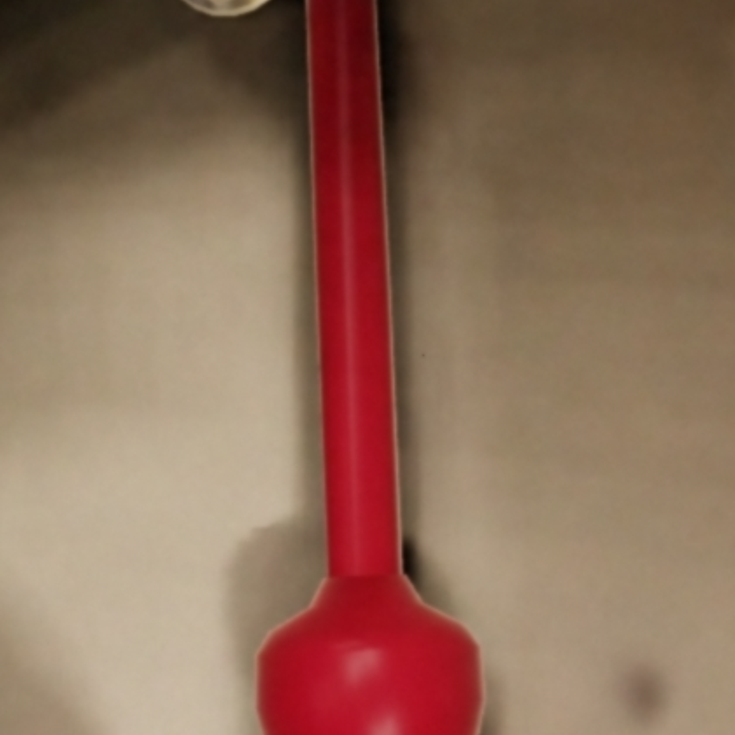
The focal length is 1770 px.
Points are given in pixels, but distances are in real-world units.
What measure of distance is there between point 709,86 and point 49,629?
0.080 meters

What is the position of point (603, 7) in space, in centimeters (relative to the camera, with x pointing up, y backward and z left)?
(3.3, -16.7, -2.2)

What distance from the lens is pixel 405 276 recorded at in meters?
0.167

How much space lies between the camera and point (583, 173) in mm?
166

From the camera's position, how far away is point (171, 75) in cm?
17.0

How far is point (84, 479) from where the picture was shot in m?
0.168

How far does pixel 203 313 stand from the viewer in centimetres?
16.8

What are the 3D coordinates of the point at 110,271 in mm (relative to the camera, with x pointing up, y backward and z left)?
(9, -169, 24)

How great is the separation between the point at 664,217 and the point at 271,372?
39mm

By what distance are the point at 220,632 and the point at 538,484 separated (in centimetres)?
3.3

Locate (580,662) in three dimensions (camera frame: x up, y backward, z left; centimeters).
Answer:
(-2.7, -16.3, -2.0)

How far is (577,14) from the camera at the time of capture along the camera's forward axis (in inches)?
6.59

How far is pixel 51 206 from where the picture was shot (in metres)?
0.170

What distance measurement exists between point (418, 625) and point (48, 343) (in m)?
0.048

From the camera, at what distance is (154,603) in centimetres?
16.6

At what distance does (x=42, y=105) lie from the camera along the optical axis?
0.170 m
